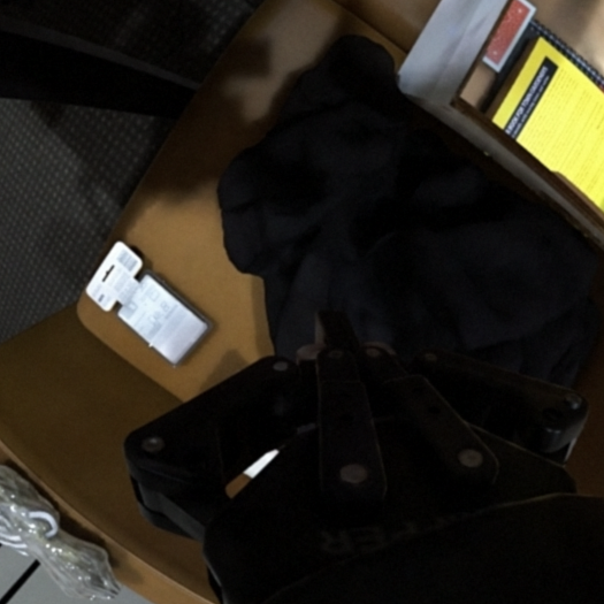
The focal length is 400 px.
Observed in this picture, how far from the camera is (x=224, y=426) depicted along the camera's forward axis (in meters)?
0.100

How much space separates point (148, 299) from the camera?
0.506m

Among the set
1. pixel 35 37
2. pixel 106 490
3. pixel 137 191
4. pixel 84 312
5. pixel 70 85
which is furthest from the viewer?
pixel 84 312

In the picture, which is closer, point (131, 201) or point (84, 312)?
point (131, 201)

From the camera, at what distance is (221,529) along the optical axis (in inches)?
2.66

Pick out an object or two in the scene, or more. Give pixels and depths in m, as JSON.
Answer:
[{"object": "blister pack", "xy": [159, 306], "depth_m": 0.509}]

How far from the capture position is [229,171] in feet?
1.154

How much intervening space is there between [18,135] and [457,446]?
1349 mm

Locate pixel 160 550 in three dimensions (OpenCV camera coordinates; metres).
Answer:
(-0.157, 0.298, 0.397)

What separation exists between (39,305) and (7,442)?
0.947 meters

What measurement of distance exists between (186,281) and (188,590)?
0.394 m

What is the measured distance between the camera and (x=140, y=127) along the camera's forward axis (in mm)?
890

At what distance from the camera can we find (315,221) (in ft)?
1.123

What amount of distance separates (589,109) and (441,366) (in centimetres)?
40.7

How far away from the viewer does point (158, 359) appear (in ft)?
1.837

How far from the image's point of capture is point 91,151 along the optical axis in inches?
36.60

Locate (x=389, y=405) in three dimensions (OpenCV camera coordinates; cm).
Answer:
(2.3, 2.7, 10.3)
